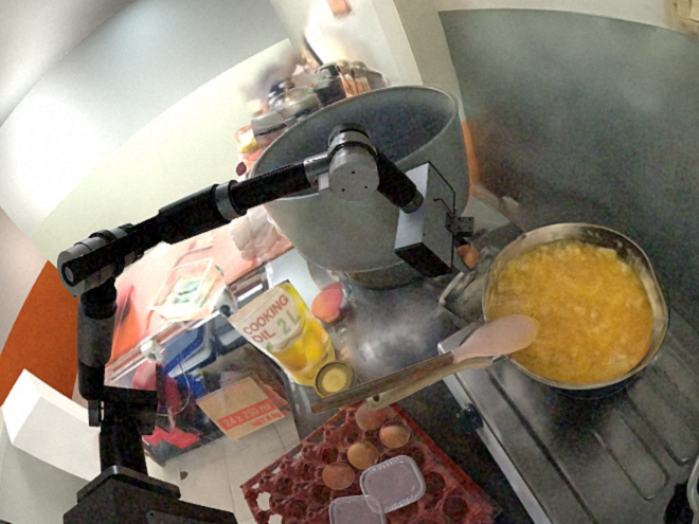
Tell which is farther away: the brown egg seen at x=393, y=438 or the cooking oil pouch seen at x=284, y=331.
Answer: The cooking oil pouch.
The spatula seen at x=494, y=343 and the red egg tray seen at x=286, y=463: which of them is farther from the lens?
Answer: That would be the red egg tray.
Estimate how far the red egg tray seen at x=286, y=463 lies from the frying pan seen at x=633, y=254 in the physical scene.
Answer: approx 641 mm
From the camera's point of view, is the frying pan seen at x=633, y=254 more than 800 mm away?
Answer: No.
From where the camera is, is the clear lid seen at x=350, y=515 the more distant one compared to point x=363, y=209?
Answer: No.
